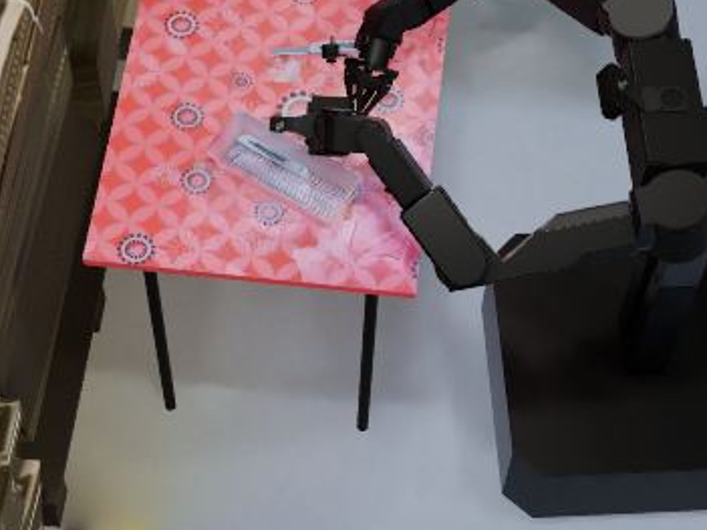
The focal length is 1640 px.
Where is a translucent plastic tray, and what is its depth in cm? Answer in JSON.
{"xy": [325, 190], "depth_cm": 305.6}
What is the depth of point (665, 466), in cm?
342.9
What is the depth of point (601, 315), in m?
3.58
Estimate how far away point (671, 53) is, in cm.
282.7
